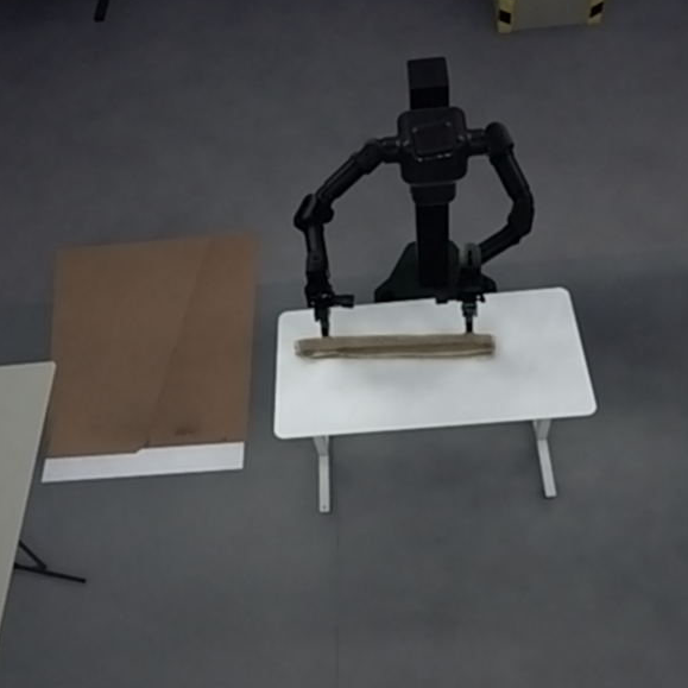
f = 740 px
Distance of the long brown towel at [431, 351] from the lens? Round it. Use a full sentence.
Measured from the camera, the long brown towel at [431, 351] is 10 feet away.
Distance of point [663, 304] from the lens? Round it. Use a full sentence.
Measured from the camera, point [663, 304] is 13 feet away.
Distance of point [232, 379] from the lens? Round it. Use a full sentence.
Measured from the camera, point [232, 379] is 13 feet away.
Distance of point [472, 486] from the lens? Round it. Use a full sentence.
Measured from the camera, point [472, 486] is 11 feet away.
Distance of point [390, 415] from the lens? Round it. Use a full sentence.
Measured from the camera, point [390, 415] is 9 feet away.
